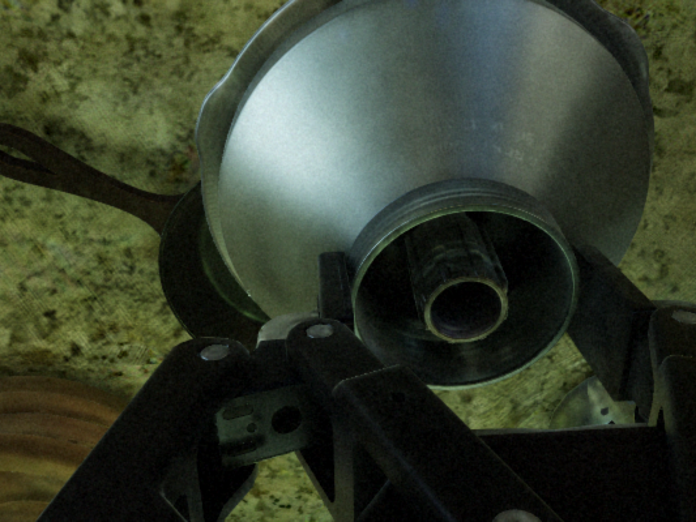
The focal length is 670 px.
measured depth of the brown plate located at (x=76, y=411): 429mm.
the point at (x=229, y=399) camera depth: 109mm.
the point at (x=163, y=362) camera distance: 112mm.
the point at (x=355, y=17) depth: 163mm.
